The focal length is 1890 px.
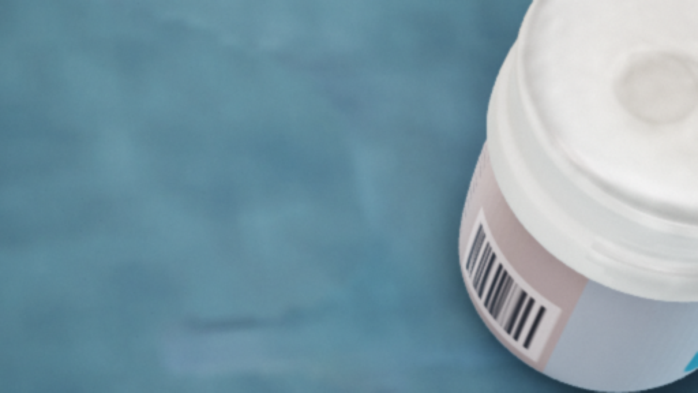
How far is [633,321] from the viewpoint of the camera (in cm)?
39.0

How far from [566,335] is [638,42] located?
0.222ft

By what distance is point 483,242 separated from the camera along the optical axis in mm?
408

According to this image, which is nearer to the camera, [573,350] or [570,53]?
[570,53]

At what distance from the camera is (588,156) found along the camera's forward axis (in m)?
0.36

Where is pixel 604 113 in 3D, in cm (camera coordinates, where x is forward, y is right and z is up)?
(36.3, 4.9, 1.6)

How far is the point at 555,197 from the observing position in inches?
14.58

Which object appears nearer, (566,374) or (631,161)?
(631,161)

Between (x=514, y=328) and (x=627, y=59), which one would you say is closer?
(x=627, y=59)

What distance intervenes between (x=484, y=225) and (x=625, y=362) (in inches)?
1.65

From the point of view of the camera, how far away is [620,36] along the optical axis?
14.65 inches

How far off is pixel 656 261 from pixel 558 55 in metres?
0.04

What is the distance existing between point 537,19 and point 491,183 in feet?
0.13

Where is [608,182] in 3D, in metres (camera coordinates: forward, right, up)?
(0.357, 0.049, 0.003)

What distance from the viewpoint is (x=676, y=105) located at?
36.5cm

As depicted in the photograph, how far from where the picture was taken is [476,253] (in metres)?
0.41

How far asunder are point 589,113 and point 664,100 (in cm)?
1.5

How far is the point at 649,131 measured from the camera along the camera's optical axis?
0.36 meters

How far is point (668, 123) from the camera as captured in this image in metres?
0.36

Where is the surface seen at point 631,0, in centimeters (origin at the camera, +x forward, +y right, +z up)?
(37.7, 5.7, 3.9)
